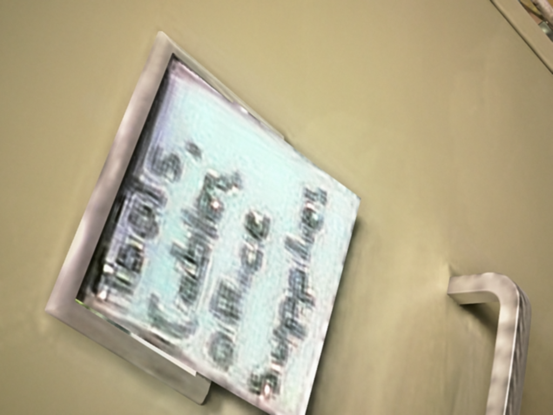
Quick one: depth of pixel <465, 379>?
A. 77.1 centimeters B. 7.4 centimeters C. 35.4 centimeters D. 16.2 centimeters

C

depth from camera for pixel <49, 358>
A. 14.6 centimeters B. 9.0 centimeters C. 23.6 centimeters

C

Please report the distance between the lens and pixel <374, 143>.
A. 178.9 centimeters B. 103.1 centimeters C. 59.4 centimeters D. 34.3 centimeters

D

I'm checking: pixel <172, 266> further than 14 centimeters from the camera?
A. No B. Yes

B

